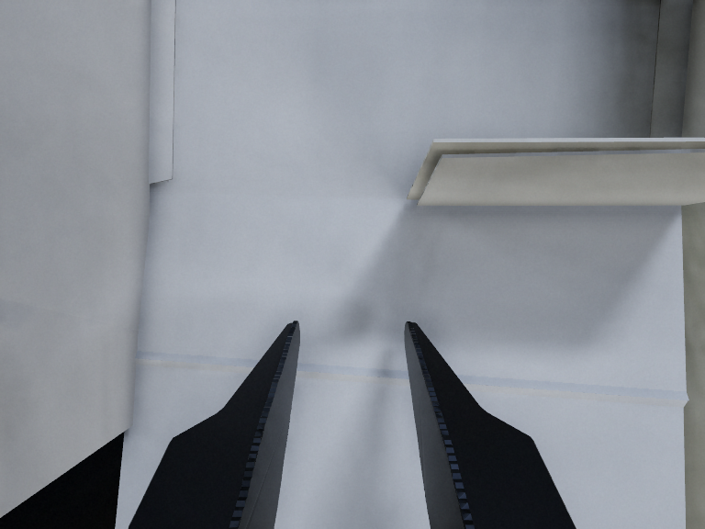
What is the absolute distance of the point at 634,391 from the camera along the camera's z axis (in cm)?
8.6

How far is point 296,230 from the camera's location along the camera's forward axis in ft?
0.321

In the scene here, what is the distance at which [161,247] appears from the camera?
3.98 inches

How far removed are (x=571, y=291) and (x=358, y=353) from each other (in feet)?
0.202

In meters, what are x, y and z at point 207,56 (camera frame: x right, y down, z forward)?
(-0.044, -0.064, 0.100)

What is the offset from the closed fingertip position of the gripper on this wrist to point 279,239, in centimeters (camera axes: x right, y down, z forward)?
(-2.2, -2.3, 1.7)

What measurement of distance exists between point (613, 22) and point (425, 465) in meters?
0.122

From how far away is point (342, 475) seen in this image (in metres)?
0.091

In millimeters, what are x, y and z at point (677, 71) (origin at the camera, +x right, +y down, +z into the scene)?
(87, -52, 87)

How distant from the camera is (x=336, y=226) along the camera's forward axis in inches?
3.81

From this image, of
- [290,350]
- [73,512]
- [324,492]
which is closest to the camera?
[290,350]

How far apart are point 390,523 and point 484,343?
56 millimetres

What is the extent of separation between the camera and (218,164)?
10.1cm

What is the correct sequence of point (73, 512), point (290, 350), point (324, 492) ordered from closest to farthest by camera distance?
point (290, 350)
point (324, 492)
point (73, 512)

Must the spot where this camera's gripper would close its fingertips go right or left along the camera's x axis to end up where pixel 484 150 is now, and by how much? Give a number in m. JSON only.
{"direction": "right", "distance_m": 0.019}

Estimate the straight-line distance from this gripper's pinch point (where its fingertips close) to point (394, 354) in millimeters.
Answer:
19

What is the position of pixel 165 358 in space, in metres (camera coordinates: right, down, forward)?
(-0.056, 0.028, 0.097)

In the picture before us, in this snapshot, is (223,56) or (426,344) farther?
(223,56)

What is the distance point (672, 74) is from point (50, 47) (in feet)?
0.500

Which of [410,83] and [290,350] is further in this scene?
[410,83]

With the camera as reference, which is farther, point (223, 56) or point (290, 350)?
point (223, 56)

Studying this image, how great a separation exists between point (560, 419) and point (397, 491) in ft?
0.158

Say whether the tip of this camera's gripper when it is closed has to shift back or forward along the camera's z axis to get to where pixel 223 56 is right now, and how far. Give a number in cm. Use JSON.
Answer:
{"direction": "forward", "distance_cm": 1.8}

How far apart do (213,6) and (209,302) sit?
3.54 inches

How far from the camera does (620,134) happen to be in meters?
0.090

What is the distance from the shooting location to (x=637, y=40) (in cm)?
8.8

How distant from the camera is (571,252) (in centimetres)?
9.0
